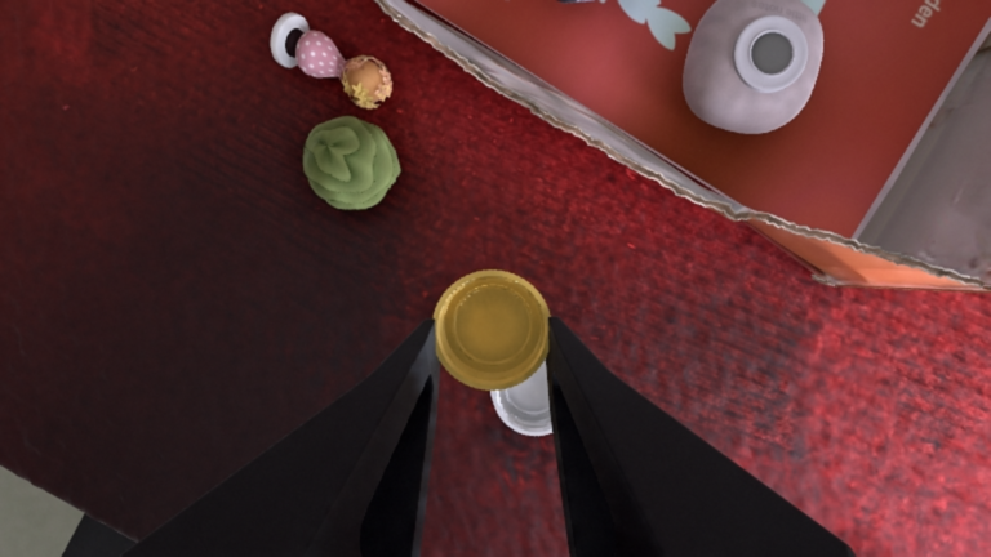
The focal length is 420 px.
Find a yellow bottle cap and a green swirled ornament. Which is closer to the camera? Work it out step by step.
Yellow bottle cap: pixel (489, 333), depth: about 12.1 cm
Green swirled ornament: pixel (349, 170), depth: about 16.0 cm
Depths: 12.1 < 16.0
Closer to the camera: yellow bottle cap
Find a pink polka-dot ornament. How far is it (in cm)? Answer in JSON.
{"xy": [369, 90], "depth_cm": 17.5}
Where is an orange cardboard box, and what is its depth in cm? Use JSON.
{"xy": [933, 226], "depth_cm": 15.9}
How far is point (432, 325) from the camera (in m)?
0.105
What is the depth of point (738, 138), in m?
0.186
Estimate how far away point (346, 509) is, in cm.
5.2
